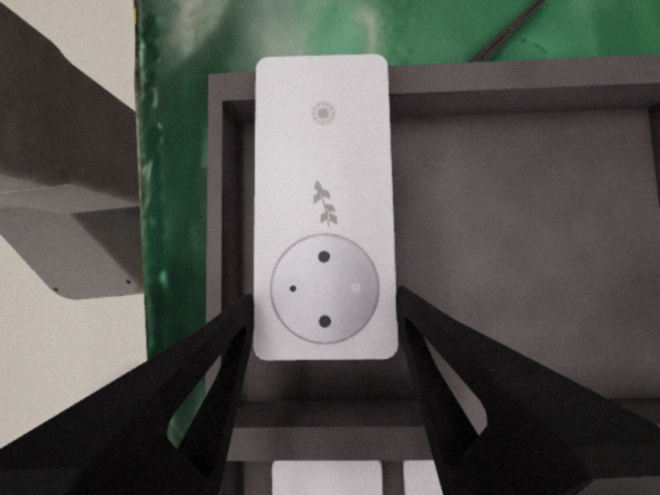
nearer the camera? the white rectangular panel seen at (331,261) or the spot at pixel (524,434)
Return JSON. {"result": "spot at pixel (524,434)"}
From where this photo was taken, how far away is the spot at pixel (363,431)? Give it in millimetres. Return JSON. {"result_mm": 127}
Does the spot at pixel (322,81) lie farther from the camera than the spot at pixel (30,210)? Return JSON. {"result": false}
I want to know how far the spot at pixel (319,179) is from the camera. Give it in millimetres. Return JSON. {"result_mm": 116}
